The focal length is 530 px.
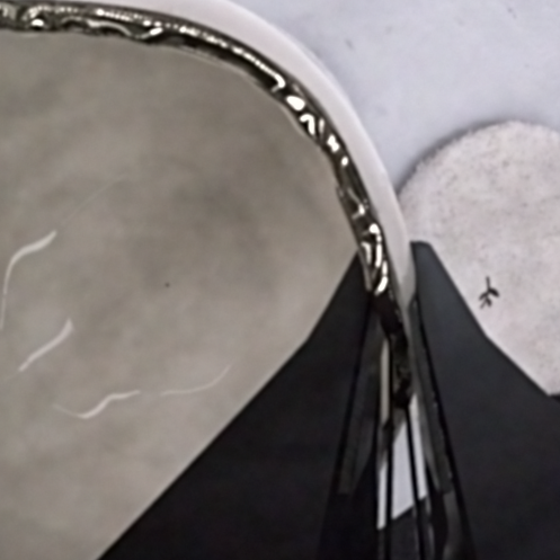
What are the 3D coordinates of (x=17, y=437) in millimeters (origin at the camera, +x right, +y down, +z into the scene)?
(-80, 49, 144)

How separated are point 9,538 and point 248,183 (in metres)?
0.115

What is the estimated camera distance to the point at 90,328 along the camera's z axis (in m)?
0.161

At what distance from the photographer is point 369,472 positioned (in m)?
0.085

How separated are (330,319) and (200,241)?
0.282ft

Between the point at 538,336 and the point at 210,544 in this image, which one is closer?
the point at 210,544

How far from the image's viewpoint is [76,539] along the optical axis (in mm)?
126

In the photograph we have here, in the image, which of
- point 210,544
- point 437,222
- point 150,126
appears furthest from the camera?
point 437,222

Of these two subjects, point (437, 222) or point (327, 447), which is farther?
point (437, 222)

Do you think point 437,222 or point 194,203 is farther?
point 437,222

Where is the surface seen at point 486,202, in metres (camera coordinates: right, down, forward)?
(0.085, -0.031, 0.206)

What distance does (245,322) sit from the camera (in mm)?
153

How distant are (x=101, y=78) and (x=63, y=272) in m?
0.063

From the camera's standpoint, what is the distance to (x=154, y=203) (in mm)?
151

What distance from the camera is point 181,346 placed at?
0.521 ft

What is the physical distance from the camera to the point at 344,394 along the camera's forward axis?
5.7 cm

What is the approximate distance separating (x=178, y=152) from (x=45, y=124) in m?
0.039

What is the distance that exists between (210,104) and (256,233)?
0.123 feet

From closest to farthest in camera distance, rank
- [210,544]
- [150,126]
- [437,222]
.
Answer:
[210,544] → [150,126] → [437,222]

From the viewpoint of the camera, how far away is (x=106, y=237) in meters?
0.156

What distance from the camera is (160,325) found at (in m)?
0.159

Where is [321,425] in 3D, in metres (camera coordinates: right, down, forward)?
(0.004, 0.015, 0.053)
